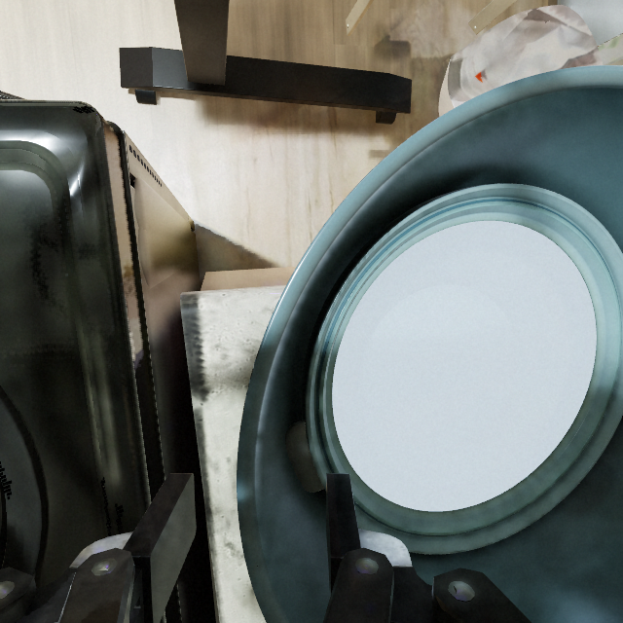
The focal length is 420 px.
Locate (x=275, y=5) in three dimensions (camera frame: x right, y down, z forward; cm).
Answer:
(-8.6, -74.4, 103.0)

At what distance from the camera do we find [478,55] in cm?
89.4

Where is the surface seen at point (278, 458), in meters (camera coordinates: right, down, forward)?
(-0.016, 0.072, 0.206)

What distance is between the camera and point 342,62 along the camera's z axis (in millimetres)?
1085

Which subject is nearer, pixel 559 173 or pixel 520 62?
pixel 559 173

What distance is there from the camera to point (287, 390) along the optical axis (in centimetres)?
21.8

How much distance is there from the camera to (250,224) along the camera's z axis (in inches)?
43.00

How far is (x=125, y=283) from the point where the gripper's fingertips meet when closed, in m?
0.12

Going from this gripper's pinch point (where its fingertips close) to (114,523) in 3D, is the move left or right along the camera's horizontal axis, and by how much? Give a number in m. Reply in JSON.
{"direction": "left", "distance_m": 0.079}

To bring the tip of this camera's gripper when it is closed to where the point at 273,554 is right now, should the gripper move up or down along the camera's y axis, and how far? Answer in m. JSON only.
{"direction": "down", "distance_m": 0.035}

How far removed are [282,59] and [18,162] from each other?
3.406 feet

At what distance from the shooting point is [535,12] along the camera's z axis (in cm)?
82.7

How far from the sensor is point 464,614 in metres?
0.08

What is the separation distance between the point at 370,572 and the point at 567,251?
23.8 cm

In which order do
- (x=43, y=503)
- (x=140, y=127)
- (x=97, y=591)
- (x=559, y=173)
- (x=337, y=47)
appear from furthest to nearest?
(x=337, y=47), (x=140, y=127), (x=559, y=173), (x=43, y=503), (x=97, y=591)

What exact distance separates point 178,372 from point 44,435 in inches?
7.50

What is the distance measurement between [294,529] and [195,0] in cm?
73.3

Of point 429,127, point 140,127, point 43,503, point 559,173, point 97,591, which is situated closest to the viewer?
point 97,591

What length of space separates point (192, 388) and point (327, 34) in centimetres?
110.3

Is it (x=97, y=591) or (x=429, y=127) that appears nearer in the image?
(x=97, y=591)

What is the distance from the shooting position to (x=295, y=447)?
0.22 meters

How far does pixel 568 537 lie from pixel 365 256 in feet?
0.76

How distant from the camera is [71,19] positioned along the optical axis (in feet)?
3.09

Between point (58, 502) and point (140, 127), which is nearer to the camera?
point (58, 502)

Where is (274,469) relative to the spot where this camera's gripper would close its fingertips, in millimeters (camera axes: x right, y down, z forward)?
(-1, 12, 60)

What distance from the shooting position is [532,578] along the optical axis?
0.26 metres

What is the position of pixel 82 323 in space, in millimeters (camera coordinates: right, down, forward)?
(-102, 5, 189)
